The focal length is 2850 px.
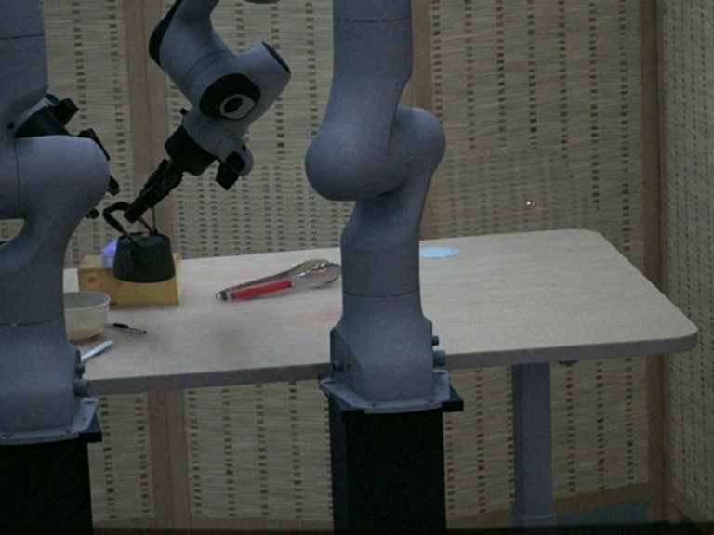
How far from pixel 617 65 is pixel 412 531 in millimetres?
1612

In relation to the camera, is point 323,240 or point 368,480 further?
point 323,240

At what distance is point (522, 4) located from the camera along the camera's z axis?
5.290 metres

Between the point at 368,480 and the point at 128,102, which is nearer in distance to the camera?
the point at 368,480

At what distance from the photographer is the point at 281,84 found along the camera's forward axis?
4304 millimetres

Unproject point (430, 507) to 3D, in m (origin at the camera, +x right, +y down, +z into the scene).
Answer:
(0.105, 0.340, 4.043)

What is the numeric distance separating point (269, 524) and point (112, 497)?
1.010ft

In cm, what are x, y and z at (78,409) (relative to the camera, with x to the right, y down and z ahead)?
(-38.5, 19.6, 395.1)

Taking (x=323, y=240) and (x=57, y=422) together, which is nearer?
(x=57, y=422)

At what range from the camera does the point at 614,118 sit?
542.6cm

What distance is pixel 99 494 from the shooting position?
5.495 metres

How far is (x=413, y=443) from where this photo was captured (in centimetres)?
401.7

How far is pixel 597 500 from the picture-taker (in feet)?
18.277

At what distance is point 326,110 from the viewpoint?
12.926 ft

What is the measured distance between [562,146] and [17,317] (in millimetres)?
1744

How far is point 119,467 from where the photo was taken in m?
5.487

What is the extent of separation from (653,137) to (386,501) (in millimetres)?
1639
